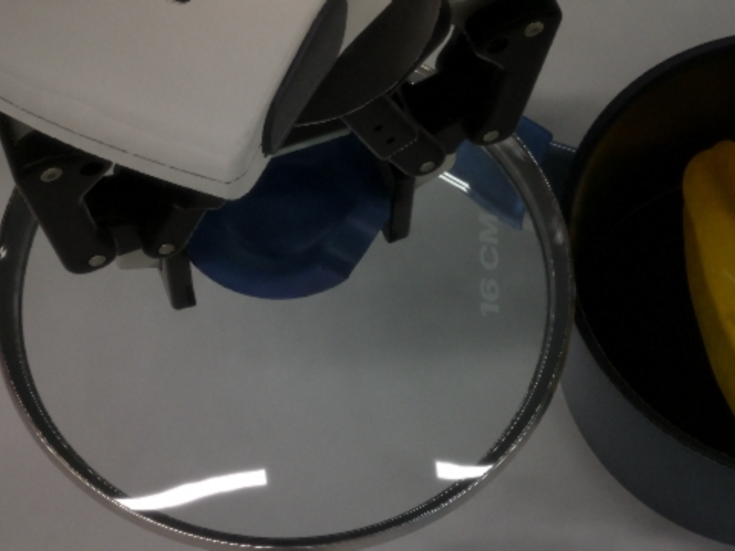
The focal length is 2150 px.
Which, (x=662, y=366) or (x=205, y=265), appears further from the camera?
(x=662, y=366)

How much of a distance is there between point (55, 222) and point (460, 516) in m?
0.278

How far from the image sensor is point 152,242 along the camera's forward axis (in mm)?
557

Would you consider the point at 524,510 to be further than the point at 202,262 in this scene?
Yes

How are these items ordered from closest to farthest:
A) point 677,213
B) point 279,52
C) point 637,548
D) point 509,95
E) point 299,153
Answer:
point 279,52 → point 509,95 → point 299,153 → point 637,548 → point 677,213

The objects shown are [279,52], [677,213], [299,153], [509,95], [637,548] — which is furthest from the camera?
[677,213]

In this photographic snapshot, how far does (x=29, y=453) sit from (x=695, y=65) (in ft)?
0.900

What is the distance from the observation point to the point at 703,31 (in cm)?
85.8

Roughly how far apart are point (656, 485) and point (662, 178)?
13.6 cm

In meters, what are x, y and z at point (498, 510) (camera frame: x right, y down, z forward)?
(0.047, 0.084, 0.767)

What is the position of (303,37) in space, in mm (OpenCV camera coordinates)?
(-12, -44, 399)

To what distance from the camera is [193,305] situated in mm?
601

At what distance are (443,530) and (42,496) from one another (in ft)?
0.469

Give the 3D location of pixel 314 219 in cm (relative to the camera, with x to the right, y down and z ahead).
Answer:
(-1.5, -1.5, 59.7)

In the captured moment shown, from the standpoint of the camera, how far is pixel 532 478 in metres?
0.772

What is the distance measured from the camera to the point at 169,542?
29.93 inches

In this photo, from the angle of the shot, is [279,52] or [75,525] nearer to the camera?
[279,52]

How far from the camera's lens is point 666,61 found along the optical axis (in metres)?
0.749

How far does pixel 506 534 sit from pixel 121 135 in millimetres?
394

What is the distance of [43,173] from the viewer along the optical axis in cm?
50.8

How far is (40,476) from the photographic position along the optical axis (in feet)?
2.528

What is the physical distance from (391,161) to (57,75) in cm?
18.0

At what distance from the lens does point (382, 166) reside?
0.592 meters
